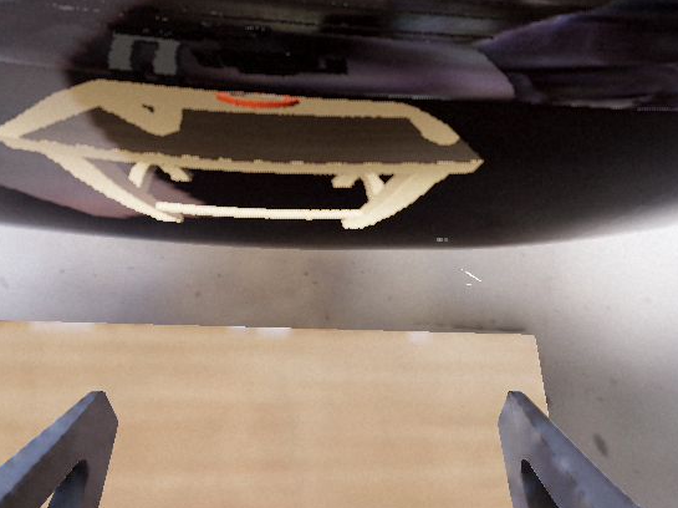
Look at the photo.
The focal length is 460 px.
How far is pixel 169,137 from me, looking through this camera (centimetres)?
23.4

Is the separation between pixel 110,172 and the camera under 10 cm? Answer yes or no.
no

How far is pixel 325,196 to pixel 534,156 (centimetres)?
12.4

